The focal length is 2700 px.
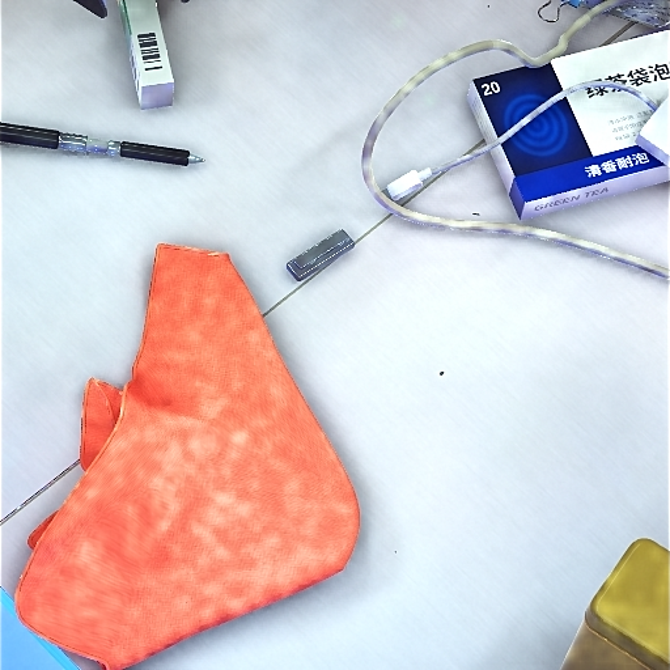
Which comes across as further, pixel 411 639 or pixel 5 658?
pixel 5 658

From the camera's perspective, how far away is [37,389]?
5.171 ft

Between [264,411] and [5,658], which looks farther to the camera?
[5,658]

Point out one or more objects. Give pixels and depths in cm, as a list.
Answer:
- cable (412, 183): 165.0 cm
- small dark grey bar (330, 250): 162.7 cm
- black pen (71, 141): 164.4 cm
- orange rag (230, 436): 151.3 cm

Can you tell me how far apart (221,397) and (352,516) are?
10.1 centimetres

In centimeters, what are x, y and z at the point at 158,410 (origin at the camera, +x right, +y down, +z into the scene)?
(-10.0, 4.3, 153.4)

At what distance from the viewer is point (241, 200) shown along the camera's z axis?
164.8 cm

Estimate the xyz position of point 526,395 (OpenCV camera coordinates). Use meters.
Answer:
(0.114, 0.036, 1.603)

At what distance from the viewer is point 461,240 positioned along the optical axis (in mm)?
1649

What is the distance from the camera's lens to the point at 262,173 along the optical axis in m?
1.66

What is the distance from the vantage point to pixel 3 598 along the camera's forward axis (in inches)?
60.19

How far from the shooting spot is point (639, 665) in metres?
1.41

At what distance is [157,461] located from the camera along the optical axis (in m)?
1.51

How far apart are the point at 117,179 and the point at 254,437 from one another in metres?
0.22

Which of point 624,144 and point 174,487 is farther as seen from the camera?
point 624,144

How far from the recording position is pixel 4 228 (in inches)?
63.94

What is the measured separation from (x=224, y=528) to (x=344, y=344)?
0.15m

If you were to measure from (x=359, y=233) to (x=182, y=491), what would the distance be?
0.736ft
